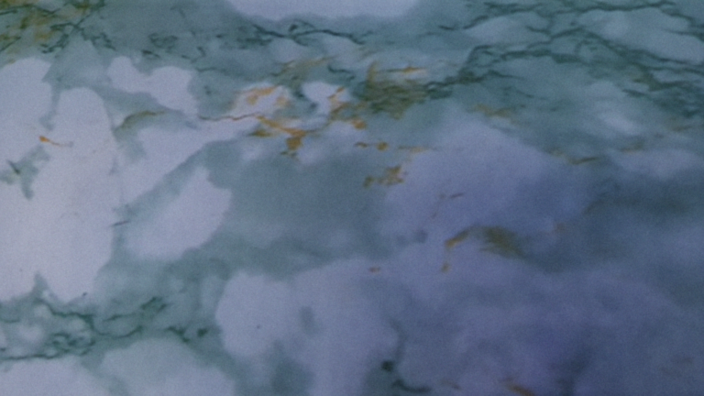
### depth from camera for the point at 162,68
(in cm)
It's 23.7 cm away.

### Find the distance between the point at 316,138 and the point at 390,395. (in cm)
Roughly 8.4 cm.

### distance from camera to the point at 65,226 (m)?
About 0.230 m from the camera.

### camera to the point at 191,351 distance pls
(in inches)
Roughly 8.0 in from the viewpoint.

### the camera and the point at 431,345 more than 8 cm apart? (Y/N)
Y

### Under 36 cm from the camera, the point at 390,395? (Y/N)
Y

